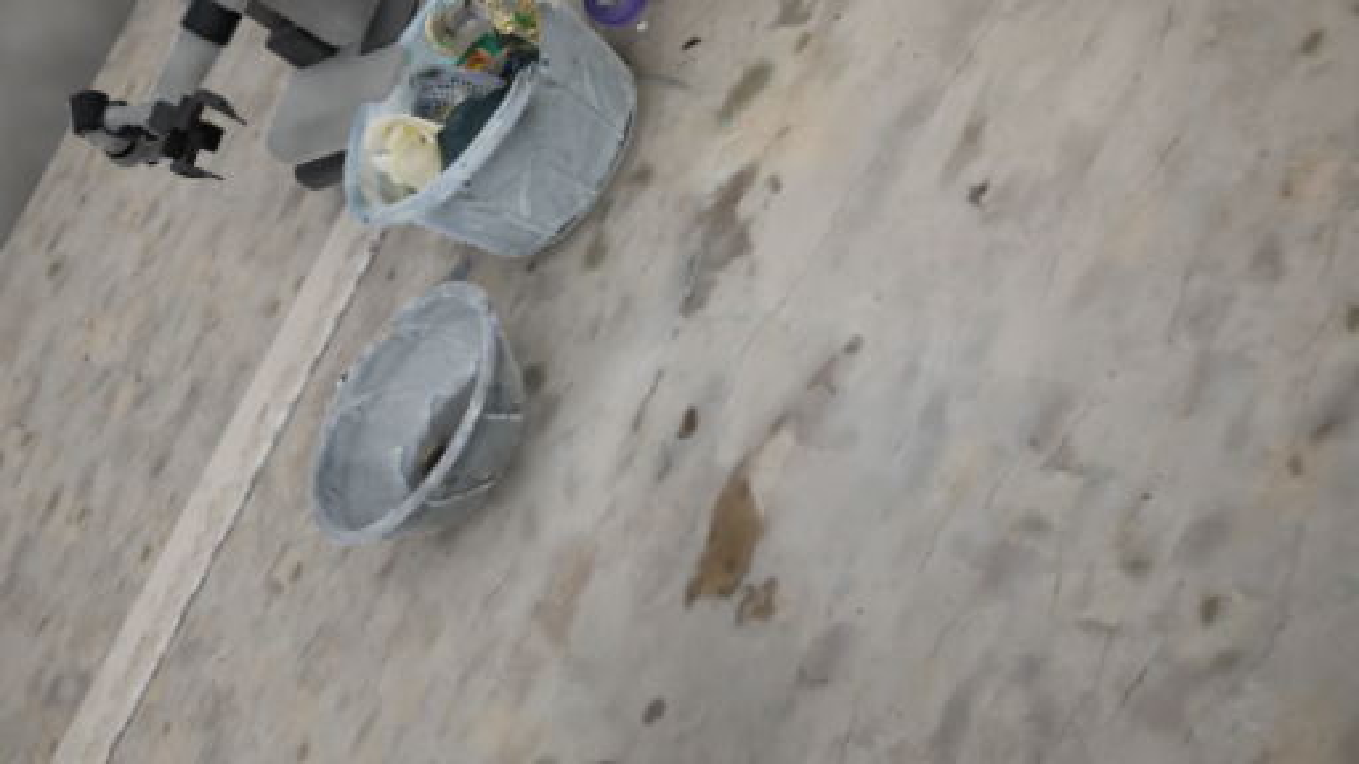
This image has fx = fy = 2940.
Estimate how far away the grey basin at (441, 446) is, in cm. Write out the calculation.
True size ≈ 42.0 cm
Edges: (363, 543), (487, 295)
Size in the image = √((487 - 363)² + (543 - 295)²) = 277 px
Depth = focal length × true size / size in the image = 2940 × 42.0 / 277 = 445.8 cm
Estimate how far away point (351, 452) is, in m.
4.686
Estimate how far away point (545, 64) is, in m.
4.513
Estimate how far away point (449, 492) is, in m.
4.382
